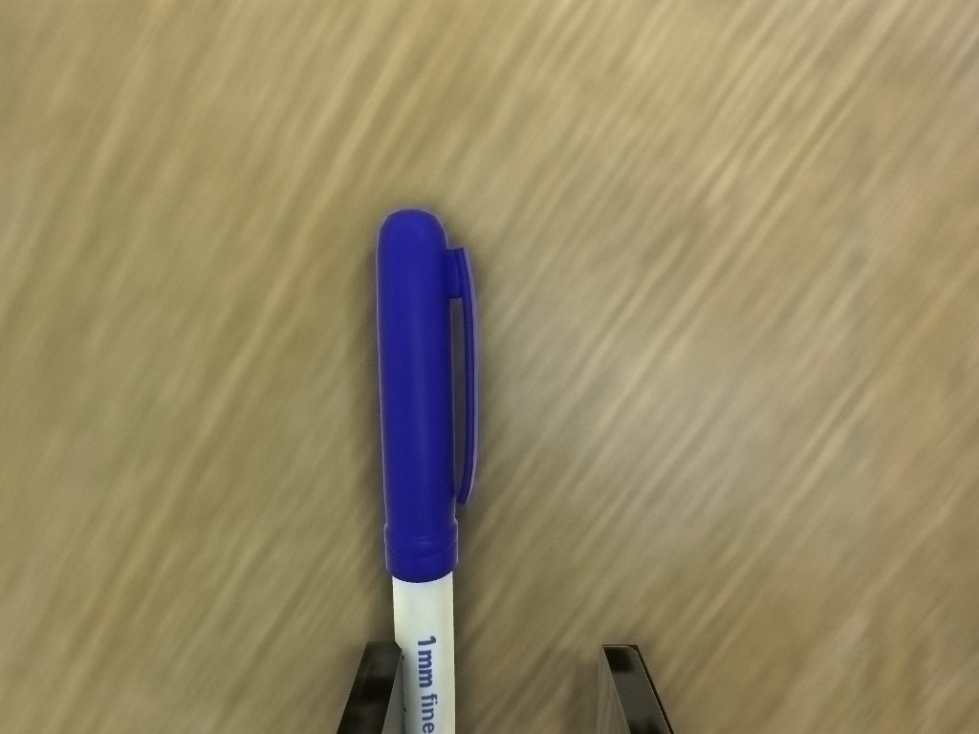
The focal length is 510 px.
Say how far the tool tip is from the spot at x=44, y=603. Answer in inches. I estimate 3.6 in.
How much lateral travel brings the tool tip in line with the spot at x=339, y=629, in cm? Estimate: 3.2 cm left.
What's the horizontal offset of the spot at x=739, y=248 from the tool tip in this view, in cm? About 4.4 cm right, I think.
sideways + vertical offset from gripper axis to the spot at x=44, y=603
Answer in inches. The gripper should go 3.5 in left and 0.5 in up.
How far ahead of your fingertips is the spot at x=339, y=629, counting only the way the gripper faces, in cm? 0.7 cm.
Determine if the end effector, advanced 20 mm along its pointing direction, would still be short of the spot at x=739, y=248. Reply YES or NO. NO
